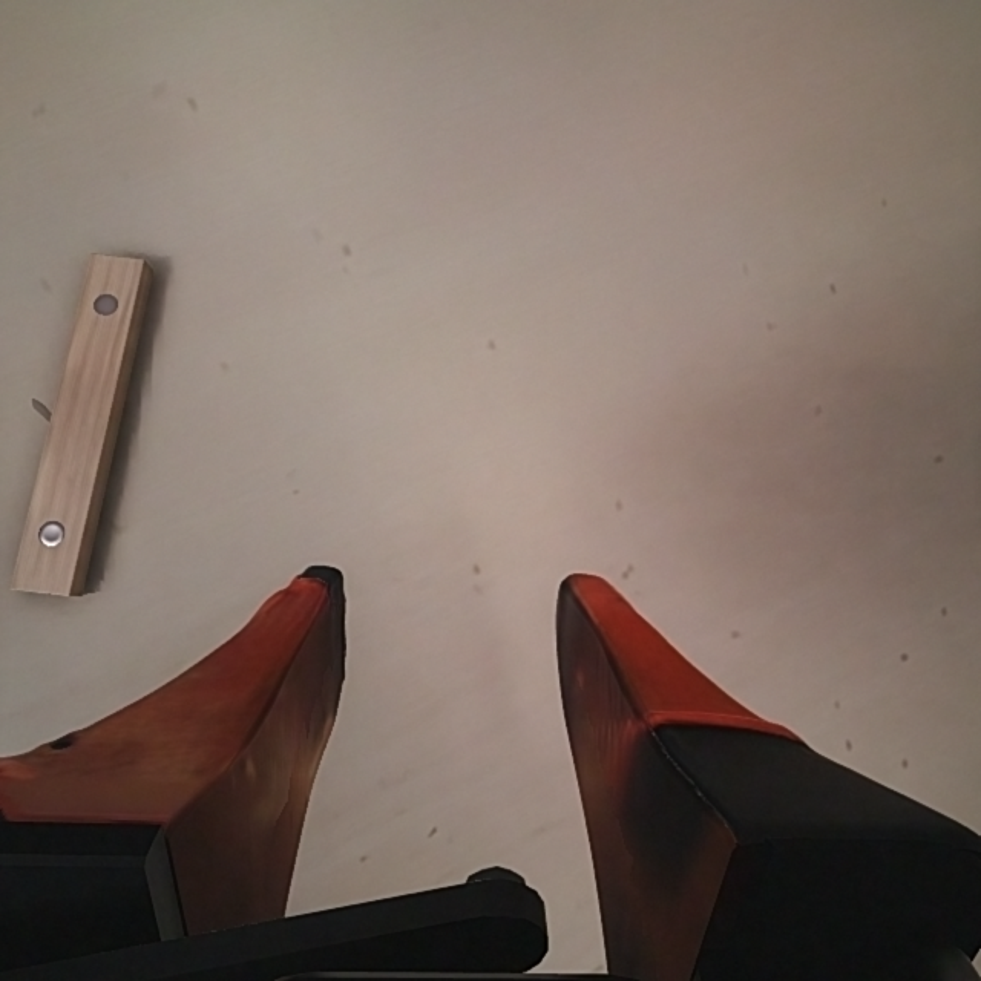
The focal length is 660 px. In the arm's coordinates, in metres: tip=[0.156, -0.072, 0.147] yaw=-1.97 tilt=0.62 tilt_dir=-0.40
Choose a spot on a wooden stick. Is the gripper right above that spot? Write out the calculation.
Wooden stick: pixel (71, 538)
Where the gripper would land: (454, 610)
Gap right in the image: about -0.116 m
Gap up in the image: about 0.017 m
Image right, in the arm's axes = (cos(yaw), sin(yaw)) = (cos(-1.97), sin(-1.97)) = (-0.389, -0.921)
Image up, in the arm's axes = (-sin(yaw), cos(yaw)) = (0.921, -0.389)
Move = gap right * image right + gap up * image up = -0.116 * (-0.389, -0.921) + 0.017 * (0.921, -0.389) = (0.061, 0.100) m
Target = tip + move = (0.156, -0.072) + (0.061, 0.100) = (0.217, 0.028) m
Length of the move = sqrt(0.061^2 + 0.100^2) = 0.117 m
Lined up (within 0.02 m)? 0.117 >= 0.02, so no
